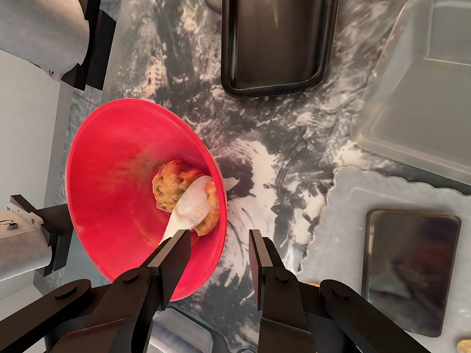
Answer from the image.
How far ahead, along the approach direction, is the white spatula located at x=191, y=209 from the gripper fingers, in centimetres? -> 10.3 centimetres
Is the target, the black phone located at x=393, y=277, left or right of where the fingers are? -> right
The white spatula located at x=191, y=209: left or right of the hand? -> left
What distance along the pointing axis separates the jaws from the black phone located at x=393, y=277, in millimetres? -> 64 millimetres
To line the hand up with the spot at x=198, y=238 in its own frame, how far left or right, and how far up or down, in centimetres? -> left: 5.1 centimetres / down: 7.4 centimetres
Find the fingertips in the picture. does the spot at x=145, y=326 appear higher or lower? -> lower
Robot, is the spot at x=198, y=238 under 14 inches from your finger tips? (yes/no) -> yes
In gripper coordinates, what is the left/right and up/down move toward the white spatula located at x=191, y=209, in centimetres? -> left: 5.1 centimetres / down: 1.2 centimetres
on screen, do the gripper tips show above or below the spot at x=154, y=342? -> above
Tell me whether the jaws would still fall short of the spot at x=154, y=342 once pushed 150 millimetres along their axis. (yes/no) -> no
